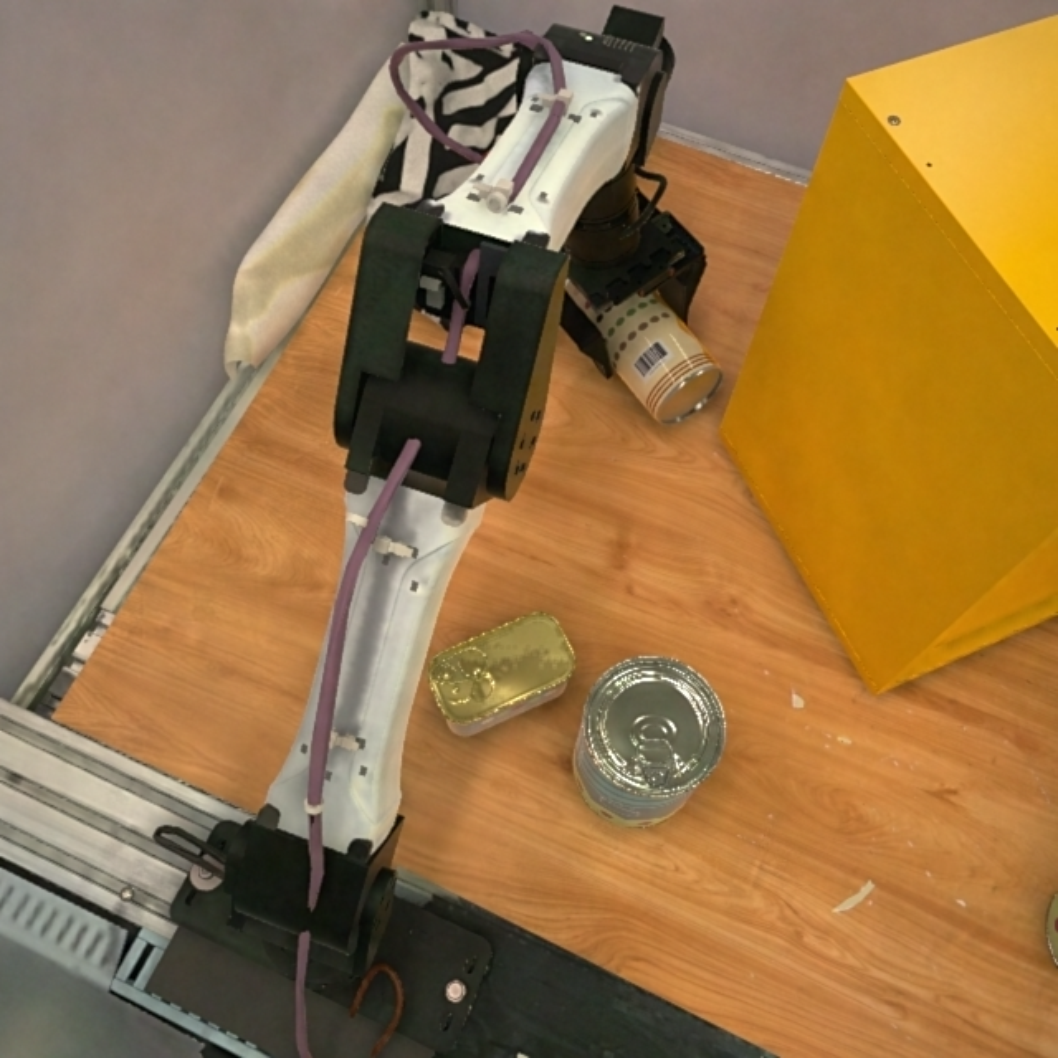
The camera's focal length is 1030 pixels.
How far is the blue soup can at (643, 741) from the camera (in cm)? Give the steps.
True span ≈ 8.5 cm
Opposite edges: (580, 727), (719, 759)
Apparent span = √((719 - 580)² + (759 - 727)²) = 143 px
Distance from the camera = focal length × true span / apparent span = 1030 × 8.5 / 143 = 61.2 cm
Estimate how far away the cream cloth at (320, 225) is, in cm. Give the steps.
True span ≈ 6.6 cm
Opposite edges: (284, 201), (347, 242)
Apparent span = √((347 - 284)² + (242 - 201)²) = 75 px
Distance from the camera = focal length × true span / apparent span = 1030 × 6.6 / 75 = 90.6 cm
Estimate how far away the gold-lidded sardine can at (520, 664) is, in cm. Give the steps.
True span ≈ 9.8 cm
Opposite edges: (436, 702), (568, 643)
Apparent span = √((568 - 436)² + (702 - 643)²) = 145 px
Distance from the camera = focal length × true span / apparent span = 1030 × 9.8 / 145 = 69.6 cm
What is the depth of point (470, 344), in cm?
87.4
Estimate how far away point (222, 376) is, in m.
0.91
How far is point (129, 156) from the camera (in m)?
0.68
